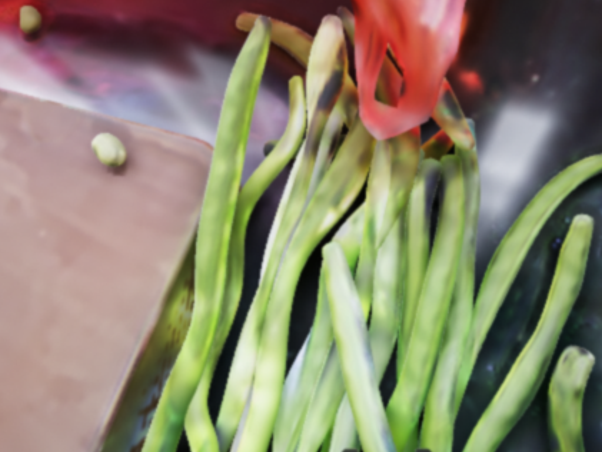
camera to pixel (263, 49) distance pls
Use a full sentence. Along the camera's viewing axis, pixel (263, 49) is 151 mm out.
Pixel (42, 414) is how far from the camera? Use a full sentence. Measured from the camera, pixel (42, 414) is 137 mm away.
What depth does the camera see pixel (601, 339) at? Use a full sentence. In this image, the depth of pixel (601, 339) is roughly 133 mm.
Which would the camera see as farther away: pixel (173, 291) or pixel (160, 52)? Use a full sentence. Of pixel (173, 291) and pixel (160, 52), the camera is farther from pixel (160, 52).
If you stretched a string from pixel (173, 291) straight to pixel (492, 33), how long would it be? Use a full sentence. The distance from pixel (173, 291) to pixel (492, 33) is 160 mm.
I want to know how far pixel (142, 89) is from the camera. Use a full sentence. The range from the camera to pixel (142, 89) is 203 mm.
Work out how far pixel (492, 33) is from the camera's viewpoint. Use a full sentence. Pixel (492, 33) lies at roughly 182 mm from the camera.
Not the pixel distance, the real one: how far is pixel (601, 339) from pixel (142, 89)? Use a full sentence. The distance separating pixel (601, 339) and pixel (142, 89) is roughly 201 mm.
